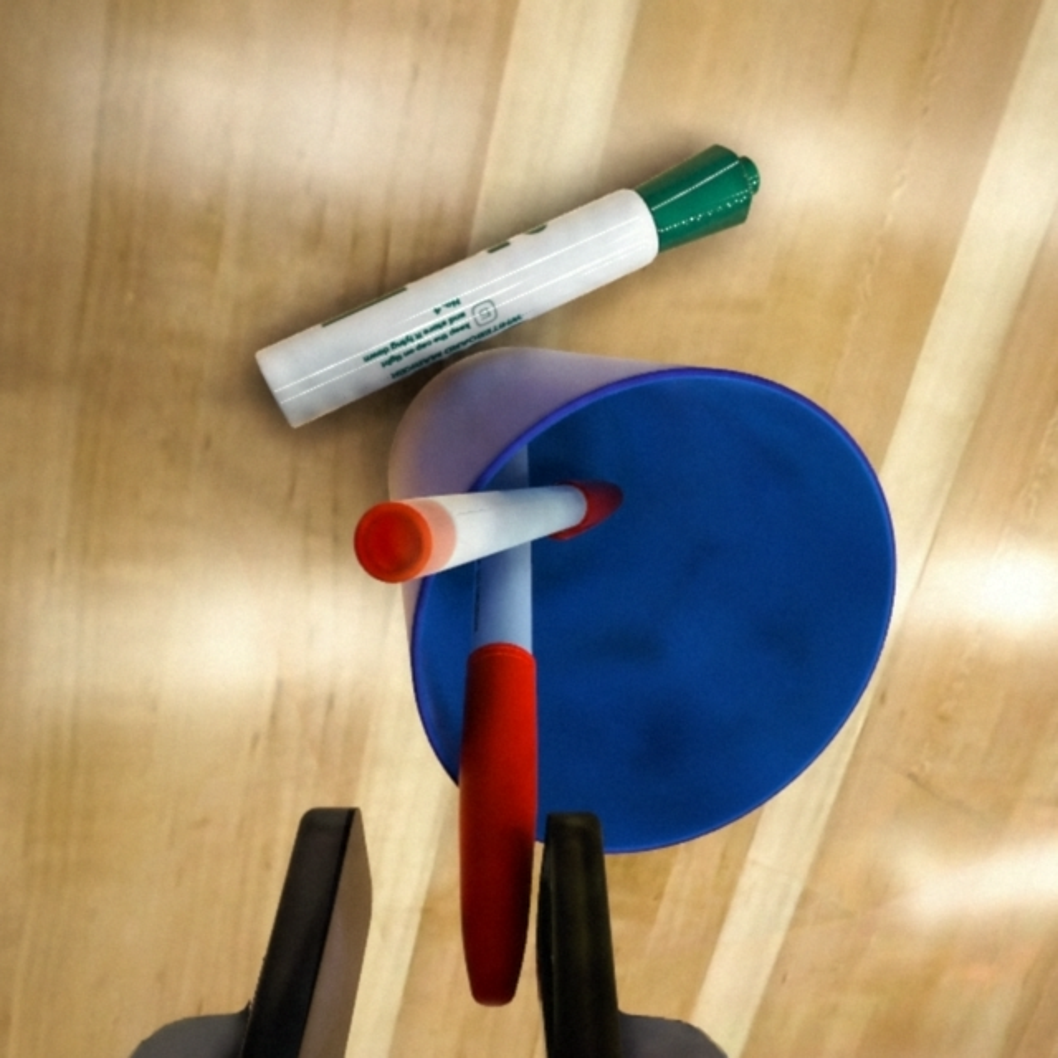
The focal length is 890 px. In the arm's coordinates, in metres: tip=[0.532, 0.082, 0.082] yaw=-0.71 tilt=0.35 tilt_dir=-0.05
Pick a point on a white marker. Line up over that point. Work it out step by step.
White marker: at (548, 270)
Going straight down, the gripper lands at: (365, 564)
Error right in the picture ≈ 0.042 m
Error up in the picture ≈ 0.071 m
Picture right, in the arm's axes = (cos(yaw), sin(yaw)) = (cos(-0.71), sin(-0.71)) = (0.758, -0.652)
Picture up, in the arm's axes = (-sin(yaw), cos(yaw)) = (0.652, 0.758)
Move = error right × picture right + error up × picture up = 0.042 × (0.758, -0.652) + 0.071 × (0.652, 0.758) = (0.078, 0.026) m
Target = tip + move = (0.532, 0.082) + (0.078, 0.026) = (0.610, 0.108) m
Length of the move = √(0.078² + 0.026²) = 0.082 m
Lined up before moving (within 0.02 m)? 0.082 ≥ 0.02, so no
